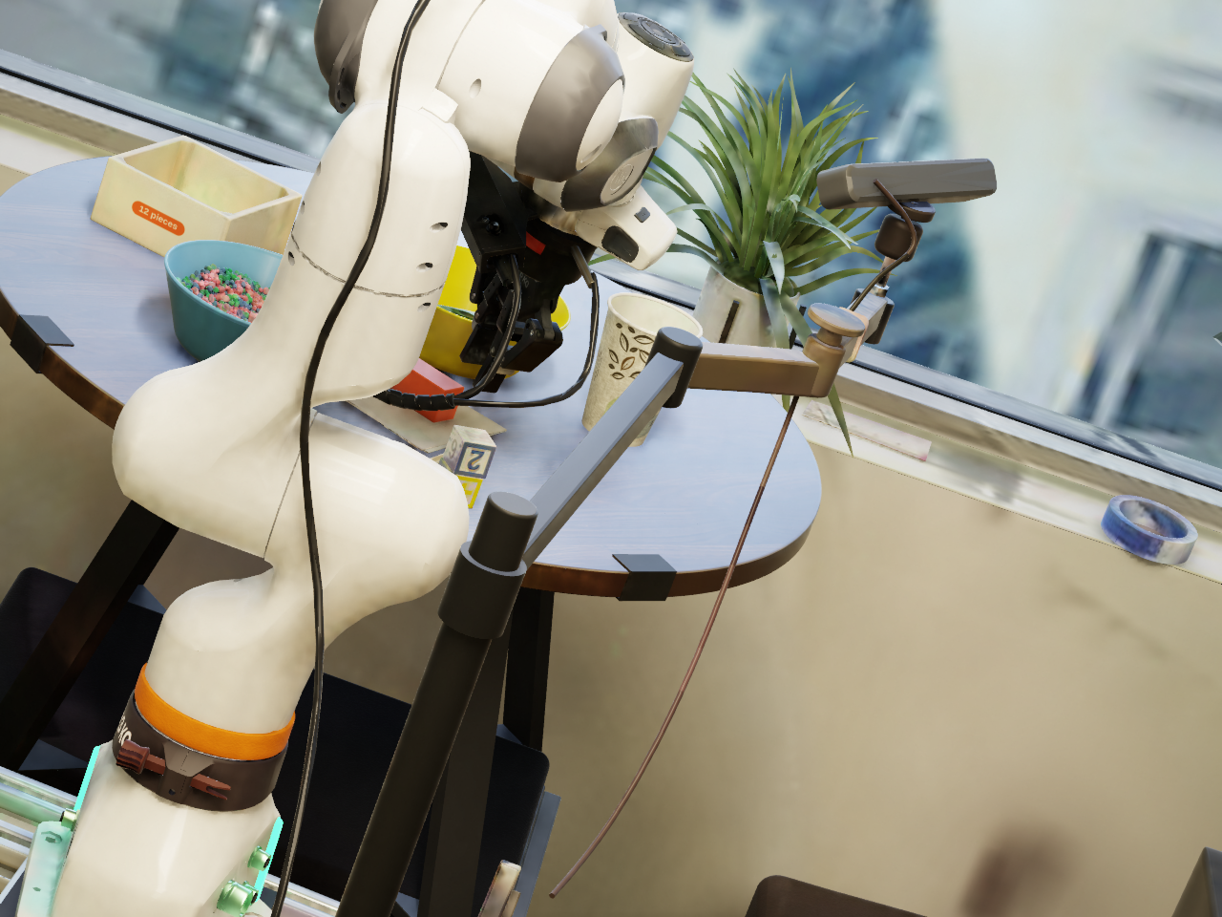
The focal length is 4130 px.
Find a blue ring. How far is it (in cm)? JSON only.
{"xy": [1137, 509], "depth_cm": 441.7}
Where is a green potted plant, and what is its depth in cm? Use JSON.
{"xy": [742, 308], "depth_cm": 429.5}
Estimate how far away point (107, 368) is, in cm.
337.5
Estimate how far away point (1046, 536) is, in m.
4.36
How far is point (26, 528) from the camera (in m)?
4.44
